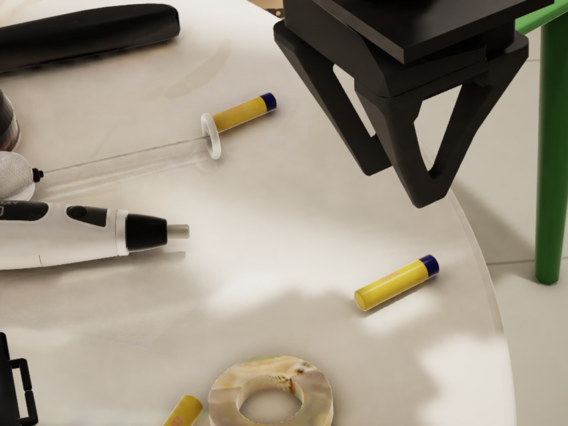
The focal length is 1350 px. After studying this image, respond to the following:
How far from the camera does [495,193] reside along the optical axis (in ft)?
5.904

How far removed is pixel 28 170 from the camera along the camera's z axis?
653 millimetres

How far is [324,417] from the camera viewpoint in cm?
53.0

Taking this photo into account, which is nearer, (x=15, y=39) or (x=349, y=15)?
(x=349, y=15)

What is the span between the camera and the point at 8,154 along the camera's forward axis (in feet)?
2.131

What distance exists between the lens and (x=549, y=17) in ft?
4.458

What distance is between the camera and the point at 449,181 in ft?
1.778

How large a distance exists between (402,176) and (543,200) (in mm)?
1074

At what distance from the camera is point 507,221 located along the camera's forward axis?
5.747ft

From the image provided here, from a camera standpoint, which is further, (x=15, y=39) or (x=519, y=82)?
(x=519, y=82)

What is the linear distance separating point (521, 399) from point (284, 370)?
3.297 ft

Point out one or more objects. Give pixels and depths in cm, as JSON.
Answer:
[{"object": "marbled ring", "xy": [277, 370], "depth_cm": 55.2}, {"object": "black handle", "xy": [58, 46], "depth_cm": 75.3}, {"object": "yellow battery", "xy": [401, 281], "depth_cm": 59.0}, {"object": "green chair", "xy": [553, 112], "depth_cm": 148.5}]

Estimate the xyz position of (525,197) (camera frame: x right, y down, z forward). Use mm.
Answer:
(320, -21, 1789)

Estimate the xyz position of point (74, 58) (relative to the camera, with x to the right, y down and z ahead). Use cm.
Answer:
(-11.8, -8.7, 76.1)

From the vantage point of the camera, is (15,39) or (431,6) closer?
(431,6)

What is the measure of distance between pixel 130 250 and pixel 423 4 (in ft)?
0.687

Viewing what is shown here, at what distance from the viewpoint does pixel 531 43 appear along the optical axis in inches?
81.92

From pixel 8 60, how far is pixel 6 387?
315 mm
